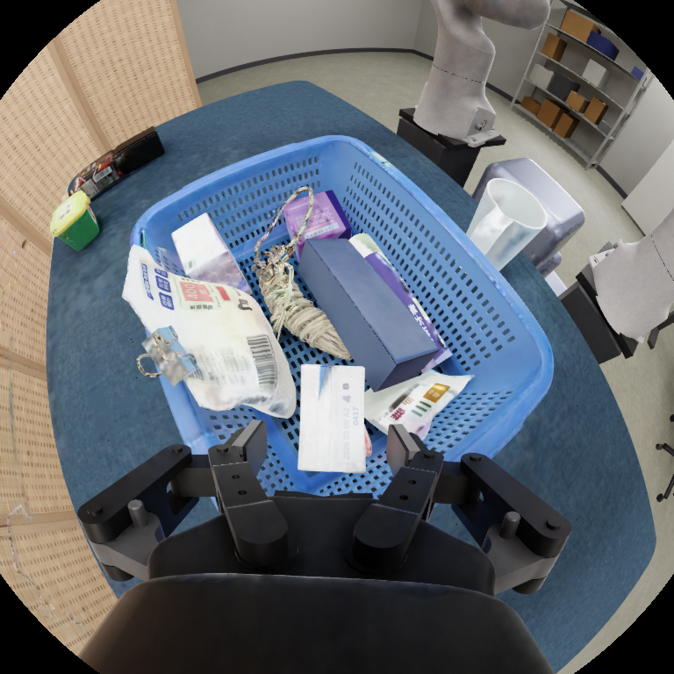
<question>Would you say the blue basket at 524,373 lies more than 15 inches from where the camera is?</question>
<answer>Nope</answer>
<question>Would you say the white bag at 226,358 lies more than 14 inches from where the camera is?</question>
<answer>Nope</answer>
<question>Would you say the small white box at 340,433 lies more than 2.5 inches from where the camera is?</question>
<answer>Yep</answer>
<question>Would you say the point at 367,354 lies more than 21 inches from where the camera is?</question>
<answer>Nope</answer>
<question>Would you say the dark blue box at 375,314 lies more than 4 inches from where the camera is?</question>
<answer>Yep</answer>
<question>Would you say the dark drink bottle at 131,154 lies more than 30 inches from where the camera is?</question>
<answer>Nope</answer>
